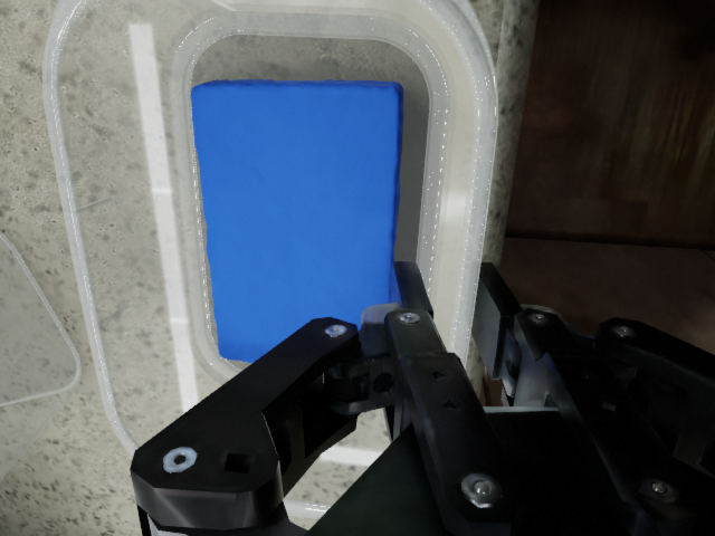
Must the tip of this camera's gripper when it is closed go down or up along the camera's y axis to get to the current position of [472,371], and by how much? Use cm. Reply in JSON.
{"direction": "down", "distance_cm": 4.0}

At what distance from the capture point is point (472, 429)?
0.08 m

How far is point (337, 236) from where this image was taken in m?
0.19

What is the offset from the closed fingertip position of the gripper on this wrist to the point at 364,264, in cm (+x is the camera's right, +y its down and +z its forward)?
(-2.5, -0.8, 2.3)

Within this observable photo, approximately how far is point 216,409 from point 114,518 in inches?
10.73

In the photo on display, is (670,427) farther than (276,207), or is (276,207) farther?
(276,207)

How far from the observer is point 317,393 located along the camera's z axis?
133mm

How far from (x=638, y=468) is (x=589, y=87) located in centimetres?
102.6

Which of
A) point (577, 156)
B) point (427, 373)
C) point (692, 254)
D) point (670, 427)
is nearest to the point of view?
point (427, 373)

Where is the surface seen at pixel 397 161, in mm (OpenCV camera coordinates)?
(14, -37, 178)

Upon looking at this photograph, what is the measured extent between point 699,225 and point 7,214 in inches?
45.37

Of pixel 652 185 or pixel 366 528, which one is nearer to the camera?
pixel 366 528

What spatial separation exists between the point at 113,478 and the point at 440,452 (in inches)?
10.91

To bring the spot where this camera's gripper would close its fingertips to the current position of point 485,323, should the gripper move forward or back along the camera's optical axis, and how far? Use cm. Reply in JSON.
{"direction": "back", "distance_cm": 2.4}

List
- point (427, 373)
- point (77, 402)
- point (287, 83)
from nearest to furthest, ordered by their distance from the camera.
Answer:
point (427, 373), point (287, 83), point (77, 402)

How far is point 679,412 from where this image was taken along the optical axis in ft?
0.38

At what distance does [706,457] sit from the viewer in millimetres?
110

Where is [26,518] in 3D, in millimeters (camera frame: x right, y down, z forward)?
(-204, 155, 318)

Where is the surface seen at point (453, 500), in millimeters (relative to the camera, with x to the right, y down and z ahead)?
(13, 32, 70)

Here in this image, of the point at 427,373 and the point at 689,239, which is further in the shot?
the point at 689,239

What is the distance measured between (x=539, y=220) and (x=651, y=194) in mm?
215

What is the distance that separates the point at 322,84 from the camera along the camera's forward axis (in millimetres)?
173

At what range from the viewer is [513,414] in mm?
99

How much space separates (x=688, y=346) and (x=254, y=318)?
0.496 ft

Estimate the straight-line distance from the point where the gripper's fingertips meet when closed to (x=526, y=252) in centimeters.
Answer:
78.2

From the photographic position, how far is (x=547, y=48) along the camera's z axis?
938mm

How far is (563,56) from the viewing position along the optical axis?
3.083 ft
